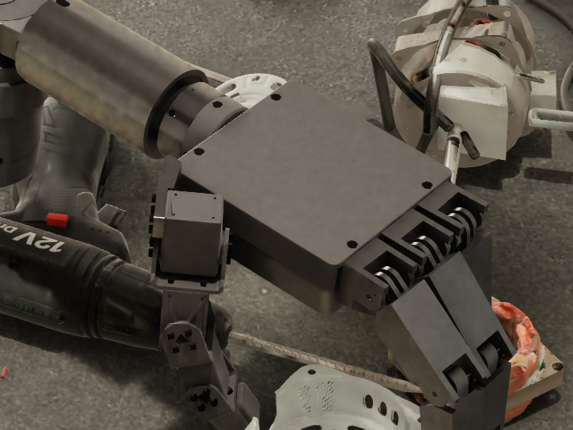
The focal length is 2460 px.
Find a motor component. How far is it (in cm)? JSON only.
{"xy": [464, 90], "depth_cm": 143.2}
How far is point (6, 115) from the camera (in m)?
1.29
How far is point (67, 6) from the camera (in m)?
1.25
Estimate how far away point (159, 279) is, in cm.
116.5
